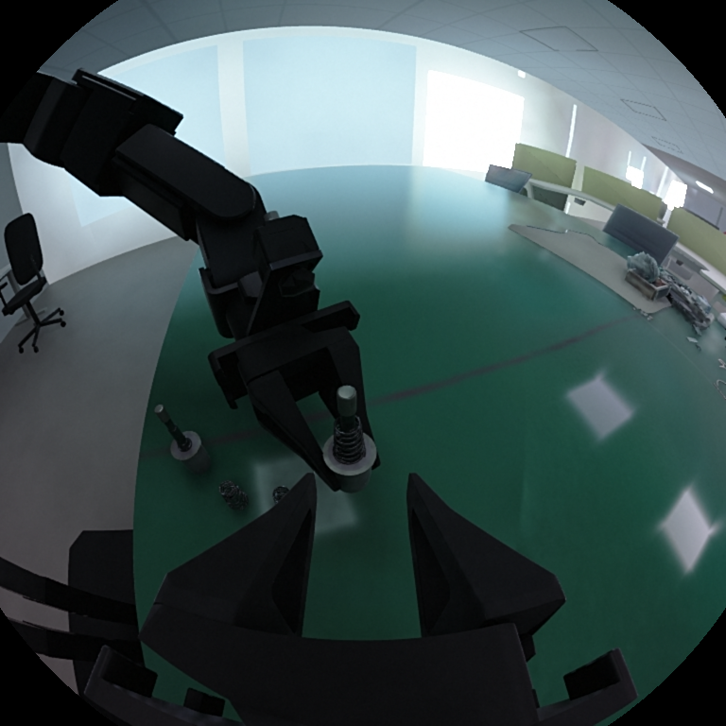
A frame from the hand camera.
Q1. Tell me the distance between the small dark coil spring at x=359, y=427 and the cylinder at x=348, y=474.
A: 52 millimeters
B: 31 millimeters
A1. B

Q2. Depth reading at the flat sheet at x=602, y=267?
A: 652 millimeters
B: 339 millimeters
A2. A

Q3. From the camera's viewpoint, is the spot at x=332, y=406 closer in than the small dark coil spring at x=359, y=427?
A: No
B: Yes
A3. A

Q4. need distance the flat sheet at x=602, y=267 to the spot at x=332, y=406
A: 894 millimeters
B: 236 millimeters
C: 460 millimeters
A4. A

Q5. which of the spot at x=525, y=517 and the cylinder at x=348, y=474 does the camera see from farther away
A: the spot at x=525, y=517
B: the cylinder at x=348, y=474
A5. A

Q6. how far behind the spot at x=519, y=466, depth-wise, is the spot at x=110, y=404?
A: 947 millimeters
B: 2062 millimeters
A6. A

